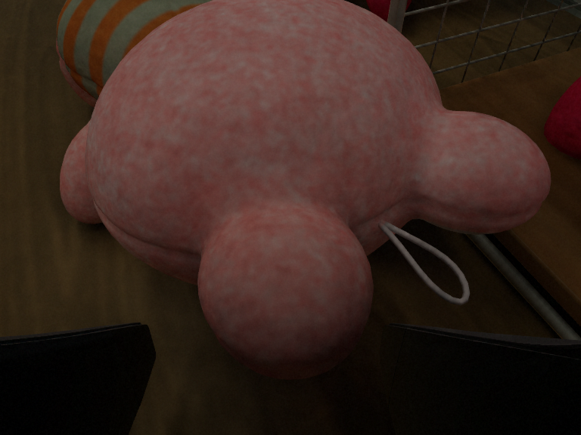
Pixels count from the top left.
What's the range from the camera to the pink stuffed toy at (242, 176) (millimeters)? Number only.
88
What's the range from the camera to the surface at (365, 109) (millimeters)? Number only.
95
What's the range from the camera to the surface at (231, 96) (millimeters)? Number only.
88
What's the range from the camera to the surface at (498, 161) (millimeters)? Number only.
98
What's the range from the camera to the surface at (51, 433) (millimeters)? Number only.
65
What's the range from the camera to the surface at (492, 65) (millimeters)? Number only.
230
